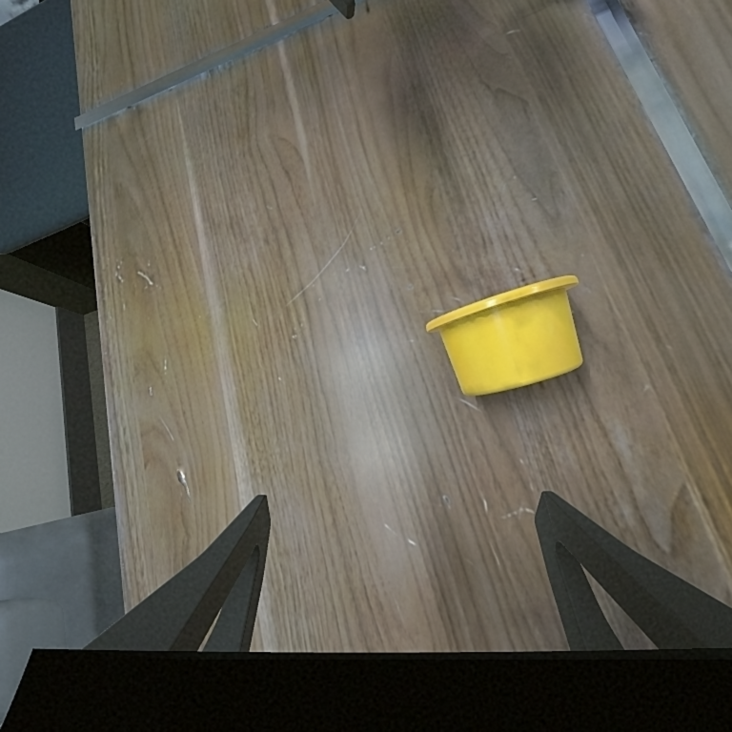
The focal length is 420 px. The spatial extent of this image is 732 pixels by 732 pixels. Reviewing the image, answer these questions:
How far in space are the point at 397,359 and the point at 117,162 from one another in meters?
0.336

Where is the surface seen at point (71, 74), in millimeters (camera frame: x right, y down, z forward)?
(-755, -748, 1076)

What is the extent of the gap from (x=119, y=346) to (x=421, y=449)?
0.884 feet

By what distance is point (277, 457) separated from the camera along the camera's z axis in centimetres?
30.5

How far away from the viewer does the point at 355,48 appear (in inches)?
13.98

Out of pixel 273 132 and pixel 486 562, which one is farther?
pixel 273 132

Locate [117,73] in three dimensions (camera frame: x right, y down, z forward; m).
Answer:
(-0.249, -0.293, 0.421)

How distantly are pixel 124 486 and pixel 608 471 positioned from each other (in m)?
0.348

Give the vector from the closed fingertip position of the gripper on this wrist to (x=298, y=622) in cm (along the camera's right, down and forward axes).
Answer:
(-5.7, 12.6, 14.3)

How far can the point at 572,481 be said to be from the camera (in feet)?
0.839

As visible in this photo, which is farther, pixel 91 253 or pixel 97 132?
pixel 91 253

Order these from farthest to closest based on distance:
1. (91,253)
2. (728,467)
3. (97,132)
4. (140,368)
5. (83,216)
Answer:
(91,253) → (83,216) → (97,132) → (140,368) → (728,467)

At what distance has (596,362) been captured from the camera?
26.5cm

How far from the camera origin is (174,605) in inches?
3.31

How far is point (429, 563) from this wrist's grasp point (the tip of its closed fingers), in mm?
156

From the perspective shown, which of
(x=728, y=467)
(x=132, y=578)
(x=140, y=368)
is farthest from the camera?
(x=140, y=368)

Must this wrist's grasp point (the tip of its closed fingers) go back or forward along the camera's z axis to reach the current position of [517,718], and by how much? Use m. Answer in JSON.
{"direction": "back", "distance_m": 0.115}

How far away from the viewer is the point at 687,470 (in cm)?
24.3

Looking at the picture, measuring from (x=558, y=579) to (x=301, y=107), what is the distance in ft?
1.263

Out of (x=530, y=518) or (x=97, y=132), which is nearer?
(x=530, y=518)

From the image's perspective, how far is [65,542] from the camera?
519mm

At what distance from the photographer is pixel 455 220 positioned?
30.5 cm

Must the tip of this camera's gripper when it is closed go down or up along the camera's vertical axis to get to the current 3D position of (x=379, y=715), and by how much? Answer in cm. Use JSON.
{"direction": "up", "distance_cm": 2.8}

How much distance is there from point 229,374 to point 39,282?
1.312 meters

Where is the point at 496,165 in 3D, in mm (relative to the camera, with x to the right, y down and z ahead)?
(95, -146, 305)

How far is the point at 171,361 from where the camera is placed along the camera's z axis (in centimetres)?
34.2

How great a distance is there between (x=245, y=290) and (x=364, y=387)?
0.129 m
